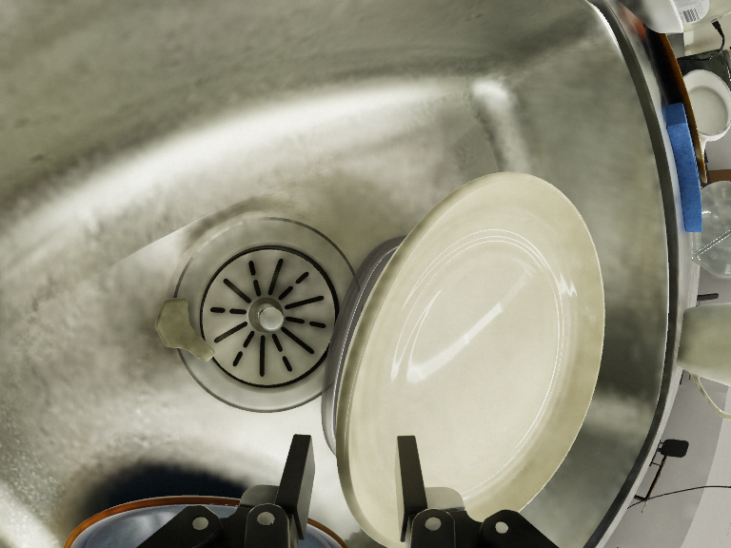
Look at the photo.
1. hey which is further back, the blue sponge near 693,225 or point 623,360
Point 623,360.
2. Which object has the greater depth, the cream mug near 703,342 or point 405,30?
The cream mug near 703,342.
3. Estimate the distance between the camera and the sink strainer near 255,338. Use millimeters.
192 millimeters.
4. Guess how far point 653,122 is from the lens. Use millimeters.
154 millimeters.
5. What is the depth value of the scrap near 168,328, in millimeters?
148 millimeters.
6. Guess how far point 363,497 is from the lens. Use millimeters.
119 millimeters.
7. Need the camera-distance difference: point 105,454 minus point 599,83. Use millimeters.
-51 millimeters.
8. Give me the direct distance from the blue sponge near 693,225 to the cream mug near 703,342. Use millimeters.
116 millimeters.
